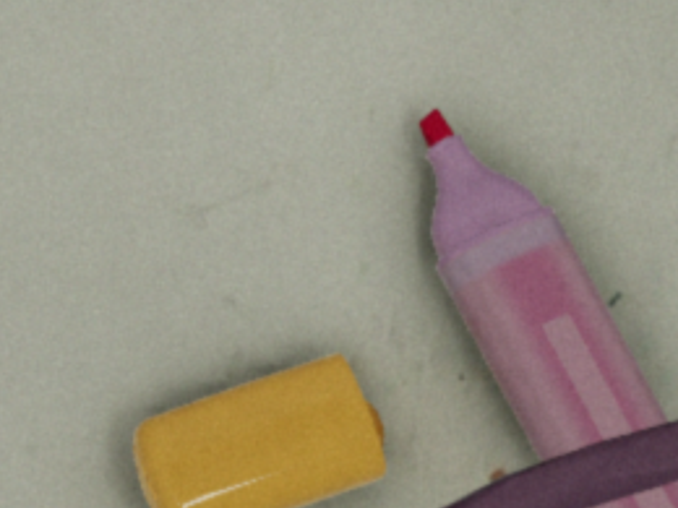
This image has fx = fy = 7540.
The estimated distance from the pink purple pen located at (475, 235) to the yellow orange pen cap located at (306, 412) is 0.05 m.
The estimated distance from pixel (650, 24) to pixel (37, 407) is 0.14 m.
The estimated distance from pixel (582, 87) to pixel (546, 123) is 0.01 m.
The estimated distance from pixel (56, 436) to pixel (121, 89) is 0.07 m.
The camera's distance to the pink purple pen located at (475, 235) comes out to 1.34 m.
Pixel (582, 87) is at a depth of 1.37 m.
